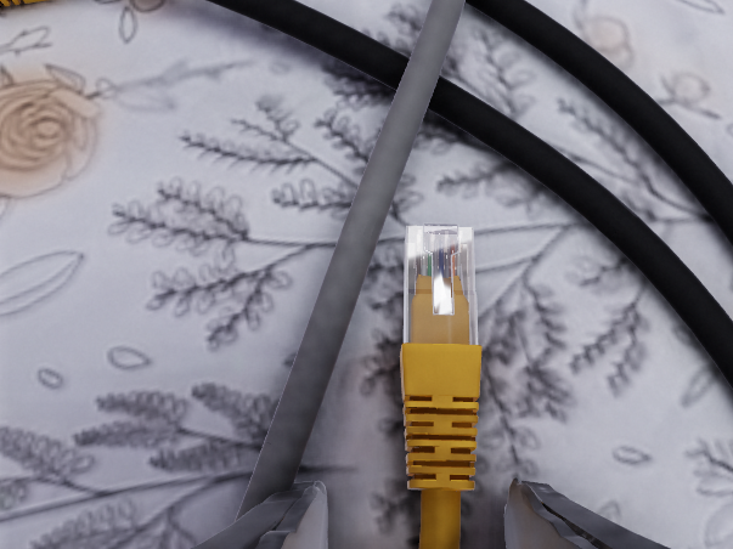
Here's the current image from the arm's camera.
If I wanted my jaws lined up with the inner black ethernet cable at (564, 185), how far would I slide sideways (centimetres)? 2.8 cm right, more or less.
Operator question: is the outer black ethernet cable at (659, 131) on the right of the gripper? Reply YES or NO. YES
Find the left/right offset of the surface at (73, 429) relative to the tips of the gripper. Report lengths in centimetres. Close to 5.7 cm left.
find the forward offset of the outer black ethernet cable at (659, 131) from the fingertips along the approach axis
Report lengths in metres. Around 0.050 m to go.
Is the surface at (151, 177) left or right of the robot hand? I'd say left.
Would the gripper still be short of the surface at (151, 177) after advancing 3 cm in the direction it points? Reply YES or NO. YES
